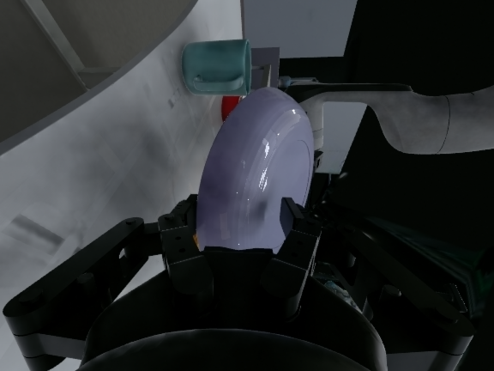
What is the true length of the teal mug @ [225, 78], not its size in pixels?
11.9 centimeters

What's the distance from my viewpoint to the teal mug @ [225, 78]?
28.9 centimeters

